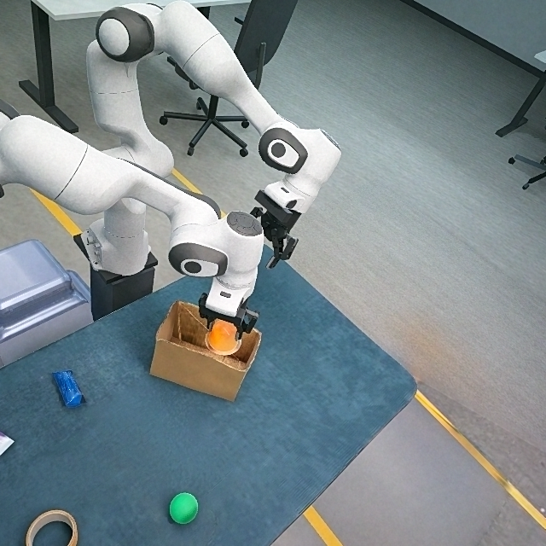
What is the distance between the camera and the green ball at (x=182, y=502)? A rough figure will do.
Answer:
Measured from the camera, the green ball at (x=182, y=502) is 1.0 meters away.
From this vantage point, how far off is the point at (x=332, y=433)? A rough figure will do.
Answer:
The camera is separated from the point at (x=332, y=433) by 1.3 meters.
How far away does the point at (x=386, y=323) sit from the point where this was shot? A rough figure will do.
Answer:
The point at (x=386, y=323) is at a depth of 2.6 meters.
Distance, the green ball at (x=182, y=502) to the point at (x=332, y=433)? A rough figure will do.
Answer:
From the green ball at (x=182, y=502) to the point at (x=332, y=433) it is 0.4 meters.
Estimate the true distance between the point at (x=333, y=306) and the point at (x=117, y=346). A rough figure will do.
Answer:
The vector from the point at (x=333, y=306) to the point at (x=117, y=346) has a length of 0.7 meters.
